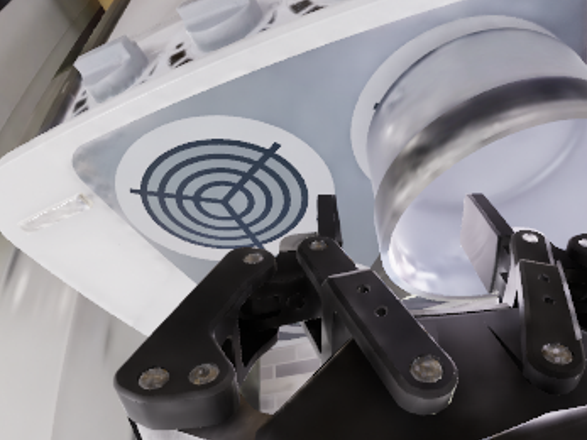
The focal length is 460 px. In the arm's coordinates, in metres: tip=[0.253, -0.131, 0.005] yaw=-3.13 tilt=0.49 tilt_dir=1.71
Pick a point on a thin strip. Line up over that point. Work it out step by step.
Thin strip: at (61, 210)
Spot straight below the gripper: (377, 130)
Offset right in the picture ≈ -0.171 m
Offset up in the picture ≈ -0.043 m
Picture right, in the arm's axes = (cos(yaw), sin(yaw)) = (cos(-3.13), sin(-3.13)) = (-1.000, -0.012)
Picture up, in the arm's axes = (-sin(yaw), cos(yaw)) = (0.012, -1.000)
Move = offset right * picture right + offset up * picture up = -0.171 * (-1.000, -0.012) + (-0.043) * (0.012, -1.000) = (0.170, 0.045) m
Target = tip + move = (0.253, -0.131) + (0.170, 0.045) = (0.423, -0.086) m
Distance to move = sqrt(0.170^2 + 0.045^2) = 0.176 m
Already lined up (within 0.02 m)? 0.176 >= 0.02, so no
